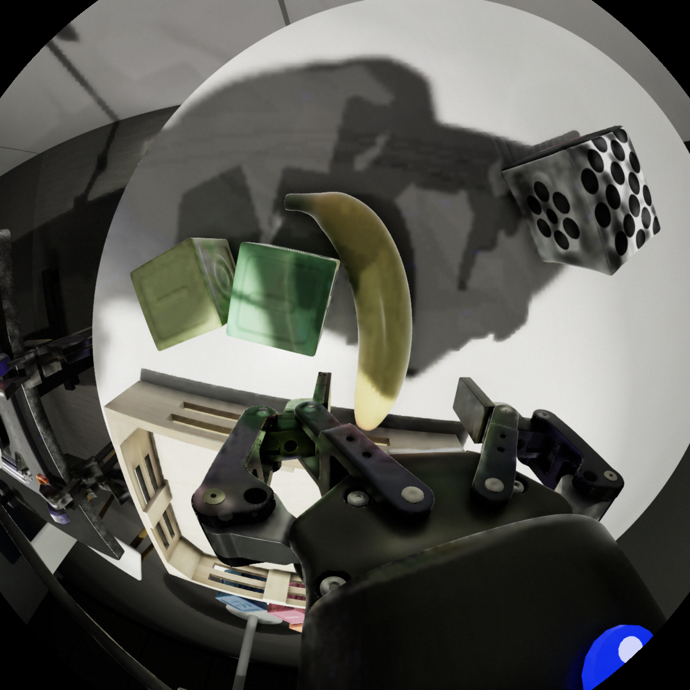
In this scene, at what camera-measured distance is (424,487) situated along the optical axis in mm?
68

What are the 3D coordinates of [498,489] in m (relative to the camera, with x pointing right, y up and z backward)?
(0.041, -0.039, -0.064)

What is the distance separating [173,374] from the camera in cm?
22.5

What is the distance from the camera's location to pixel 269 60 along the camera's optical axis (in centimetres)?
14.5

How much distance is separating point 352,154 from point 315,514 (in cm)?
20.6

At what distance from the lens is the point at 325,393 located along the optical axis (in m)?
0.129

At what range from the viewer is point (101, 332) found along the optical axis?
21.4 cm

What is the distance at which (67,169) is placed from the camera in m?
0.735

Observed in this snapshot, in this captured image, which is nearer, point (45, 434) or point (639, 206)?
point (639, 206)

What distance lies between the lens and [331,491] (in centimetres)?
7.4

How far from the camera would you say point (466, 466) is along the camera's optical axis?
8.3 centimetres

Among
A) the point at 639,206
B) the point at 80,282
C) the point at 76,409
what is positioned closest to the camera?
the point at 639,206

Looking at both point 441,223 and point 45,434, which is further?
point 45,434

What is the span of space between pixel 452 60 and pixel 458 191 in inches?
4.80

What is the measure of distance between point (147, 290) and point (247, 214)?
87 mm

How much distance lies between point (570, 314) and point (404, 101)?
0.722 feet

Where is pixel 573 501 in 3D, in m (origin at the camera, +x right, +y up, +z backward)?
(0.075, -0.051, -0.065)
